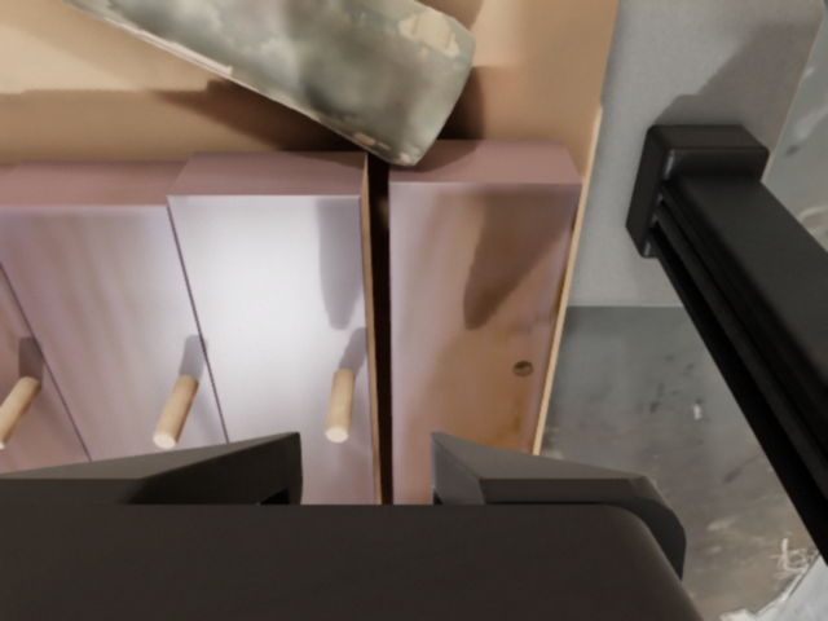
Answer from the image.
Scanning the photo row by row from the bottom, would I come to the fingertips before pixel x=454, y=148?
Yes.
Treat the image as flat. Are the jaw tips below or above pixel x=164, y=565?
Above.
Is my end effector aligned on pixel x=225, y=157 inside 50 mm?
No.
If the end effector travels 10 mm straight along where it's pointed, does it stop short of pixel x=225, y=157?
Yes.
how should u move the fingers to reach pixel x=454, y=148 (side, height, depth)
20 mm to the right, 67 mm up and 19 mm forward.
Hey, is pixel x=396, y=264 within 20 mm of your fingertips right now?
No.
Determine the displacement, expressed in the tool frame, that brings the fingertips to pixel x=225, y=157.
32 mm to the left, 65 mm up and 22 mm forward.
